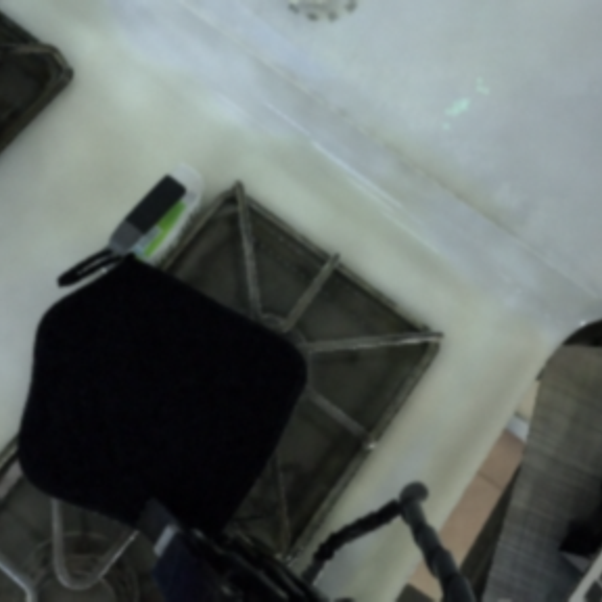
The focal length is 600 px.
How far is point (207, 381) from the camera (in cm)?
40.2
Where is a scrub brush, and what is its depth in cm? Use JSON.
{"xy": [170, 222], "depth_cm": 47.5}
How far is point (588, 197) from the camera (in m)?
0.328
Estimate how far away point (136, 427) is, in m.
0.396
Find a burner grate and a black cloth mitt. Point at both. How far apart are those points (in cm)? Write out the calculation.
Burner grate: at (21, 577), depth ≈ 40.4 cm
Black cloth mitt: at (151, 362), depth ≈ 39.8 cm
Difference in the image plane ≈ 16.9 cm
Depth difference = 40.4 - 39.8 = 0.6 cm
Straight-line distance = sqrt(difference in the image plane^2 + depth difference^2) = sqrt(16.9^2 + 0.6^2) = 16.9 cm
